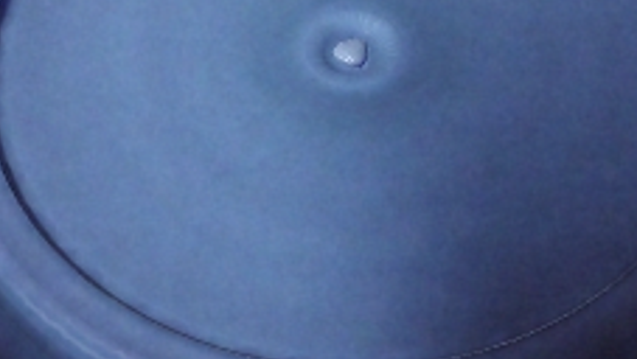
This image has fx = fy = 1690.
point (60, 222) depth (from camera) (cm) ... 10.8
Distance (point (458, 245), point (534, 164)) (cm) ... 0.8
point (408, 102) to point (60, 222) dist (cm) ... 2.4
point (503, 147) distance from lens (cm) ... 11.1
point (458, 245) z-depth (cm) ... 10.7
Distance (point (427, 253), point (197, 239)) (cm) ... 1.5
